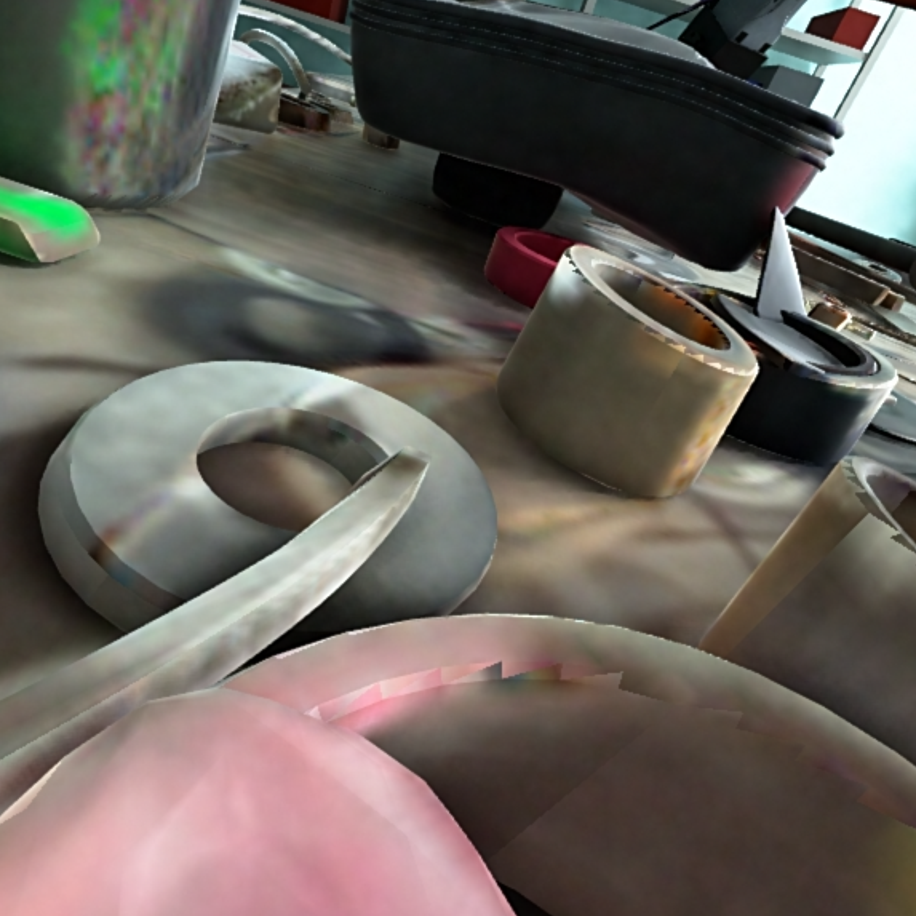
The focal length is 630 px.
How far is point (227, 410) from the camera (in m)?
0.072
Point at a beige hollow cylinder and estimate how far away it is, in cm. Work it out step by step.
Pixel: (603, 342)
Edge pixels: (525, 324), (723, 432)
Span in pixels = sqrt((723 - 525)^2 + (432 - 324)^2) = 226 px
Real span: about 3.3 cm
Depth = focal length * real span / span in pixels = 630 * 3.3 / 226 = 9.2 cm
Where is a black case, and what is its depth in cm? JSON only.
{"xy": [680, 131], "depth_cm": 14.9}
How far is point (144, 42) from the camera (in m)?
0.115
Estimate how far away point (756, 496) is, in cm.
10.2
